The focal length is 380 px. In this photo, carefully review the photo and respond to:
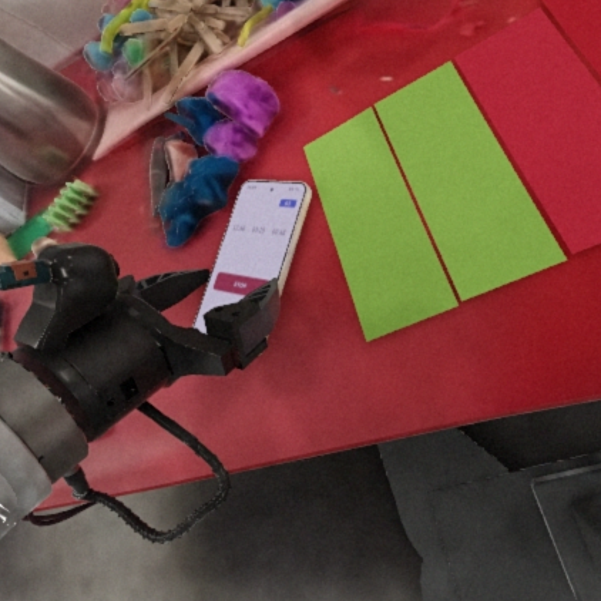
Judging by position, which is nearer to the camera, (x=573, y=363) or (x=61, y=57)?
(x=573, y=363)

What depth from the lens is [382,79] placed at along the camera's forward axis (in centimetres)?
36.5

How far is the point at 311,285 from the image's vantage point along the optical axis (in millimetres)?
334

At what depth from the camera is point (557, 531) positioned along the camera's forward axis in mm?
648

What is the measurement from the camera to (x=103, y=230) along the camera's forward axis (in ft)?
1.62

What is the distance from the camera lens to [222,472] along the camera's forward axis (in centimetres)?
24.2

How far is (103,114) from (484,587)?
1093 millimetres

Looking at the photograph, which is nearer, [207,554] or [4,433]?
[4,433]

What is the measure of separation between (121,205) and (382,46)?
0.34 m

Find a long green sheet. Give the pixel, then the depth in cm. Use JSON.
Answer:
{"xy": [383, 284], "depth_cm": 30.0}

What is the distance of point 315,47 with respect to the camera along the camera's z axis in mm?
419

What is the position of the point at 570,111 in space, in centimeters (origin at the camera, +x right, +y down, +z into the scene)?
(20.5, -14.1, 27.1)

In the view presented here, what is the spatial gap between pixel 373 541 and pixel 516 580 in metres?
0.32

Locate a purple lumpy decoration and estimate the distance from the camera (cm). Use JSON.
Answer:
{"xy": [224, 94], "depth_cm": 39.9}

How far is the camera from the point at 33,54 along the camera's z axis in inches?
25.22

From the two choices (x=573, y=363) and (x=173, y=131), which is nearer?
(x=573, y=363)

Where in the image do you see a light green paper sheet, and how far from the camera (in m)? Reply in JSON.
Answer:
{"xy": [463, 198], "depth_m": 0.290}

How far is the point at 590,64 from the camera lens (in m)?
0.28

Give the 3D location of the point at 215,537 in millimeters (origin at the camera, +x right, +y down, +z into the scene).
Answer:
(-233, 690, 1108)

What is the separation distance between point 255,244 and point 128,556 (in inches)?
51.63
